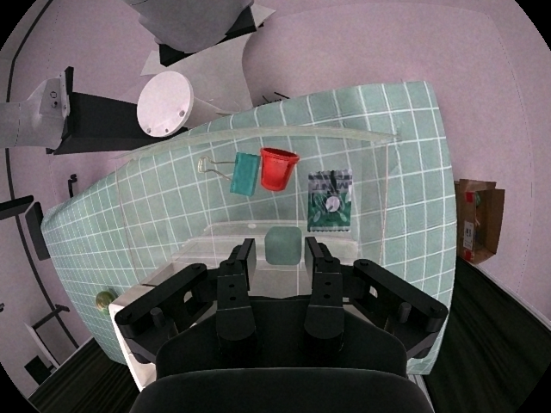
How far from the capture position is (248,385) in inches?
0.92

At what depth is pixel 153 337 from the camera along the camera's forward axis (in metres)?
0.064

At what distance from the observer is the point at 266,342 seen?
0.061 meters

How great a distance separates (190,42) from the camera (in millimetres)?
248

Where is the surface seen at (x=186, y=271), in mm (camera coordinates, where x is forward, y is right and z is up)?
(104, -47, -34)

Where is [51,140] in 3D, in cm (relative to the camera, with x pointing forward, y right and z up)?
(32.8, -57.8, 17.0)

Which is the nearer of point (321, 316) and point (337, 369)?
point (337, 369)

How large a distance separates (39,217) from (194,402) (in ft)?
5.802

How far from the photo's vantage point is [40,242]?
2.859 ft

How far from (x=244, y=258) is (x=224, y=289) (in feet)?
0.134

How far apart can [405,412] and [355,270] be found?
0.089m

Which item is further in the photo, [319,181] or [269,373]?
[319,181]

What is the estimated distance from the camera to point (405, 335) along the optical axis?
0.061m

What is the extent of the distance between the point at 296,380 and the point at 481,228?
1.275m

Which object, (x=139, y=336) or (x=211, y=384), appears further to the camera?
(x=139, y=336)

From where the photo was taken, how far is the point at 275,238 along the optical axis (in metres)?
0.161

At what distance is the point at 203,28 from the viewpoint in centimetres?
22.7
